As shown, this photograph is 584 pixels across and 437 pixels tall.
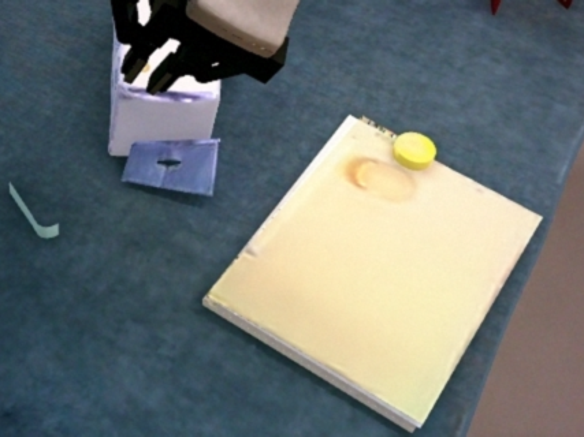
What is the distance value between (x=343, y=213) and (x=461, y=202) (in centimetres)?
12.8

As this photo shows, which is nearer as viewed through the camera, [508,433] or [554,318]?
[508,433]

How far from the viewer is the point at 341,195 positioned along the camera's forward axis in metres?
0.97

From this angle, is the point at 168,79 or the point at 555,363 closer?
the point at 168,79

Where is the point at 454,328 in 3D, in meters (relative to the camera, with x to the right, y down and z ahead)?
(0.148, 0.100, 0.892)

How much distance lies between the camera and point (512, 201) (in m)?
1.01

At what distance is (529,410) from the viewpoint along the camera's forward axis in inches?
68.57

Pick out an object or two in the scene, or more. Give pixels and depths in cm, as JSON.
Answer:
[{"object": "yellow round lid", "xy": [423, 149], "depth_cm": 101.4}, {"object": "light teal strip", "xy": [45, 231], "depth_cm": 88.9}]

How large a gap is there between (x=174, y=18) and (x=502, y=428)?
126.8cm

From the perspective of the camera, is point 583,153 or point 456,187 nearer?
point 456,187

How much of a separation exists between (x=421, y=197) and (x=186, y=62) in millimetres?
331

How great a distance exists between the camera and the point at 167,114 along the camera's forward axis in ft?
3.03

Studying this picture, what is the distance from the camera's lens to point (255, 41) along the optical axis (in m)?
0.62

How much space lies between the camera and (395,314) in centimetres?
88.9

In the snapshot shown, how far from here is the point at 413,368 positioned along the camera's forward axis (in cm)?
85.6

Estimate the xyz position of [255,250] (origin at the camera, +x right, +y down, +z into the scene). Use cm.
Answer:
(-3.4, 3.0, 90.4)

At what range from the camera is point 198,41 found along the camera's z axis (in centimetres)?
64.4

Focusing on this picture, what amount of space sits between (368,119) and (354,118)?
1.5 centimetres
